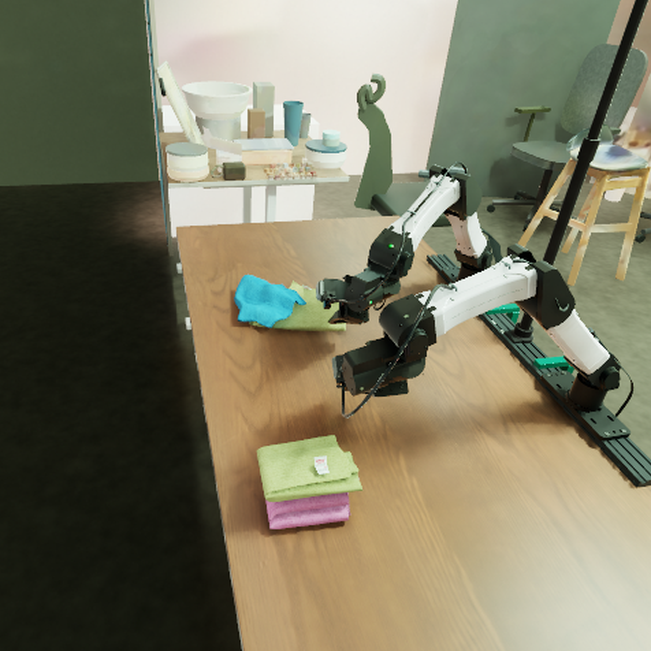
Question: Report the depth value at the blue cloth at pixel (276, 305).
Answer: roughly 1.41 metres

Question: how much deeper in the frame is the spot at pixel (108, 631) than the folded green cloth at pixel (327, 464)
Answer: roughly 0.53 metres

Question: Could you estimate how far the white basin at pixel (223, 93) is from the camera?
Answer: roughly 2.72 metres

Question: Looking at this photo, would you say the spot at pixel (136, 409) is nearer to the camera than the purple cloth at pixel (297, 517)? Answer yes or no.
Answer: no

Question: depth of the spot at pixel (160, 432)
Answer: roughly 2.04 metres

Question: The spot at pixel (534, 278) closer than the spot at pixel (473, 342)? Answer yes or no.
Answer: yes

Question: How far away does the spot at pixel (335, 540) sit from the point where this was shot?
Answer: roughly 0.88 metres

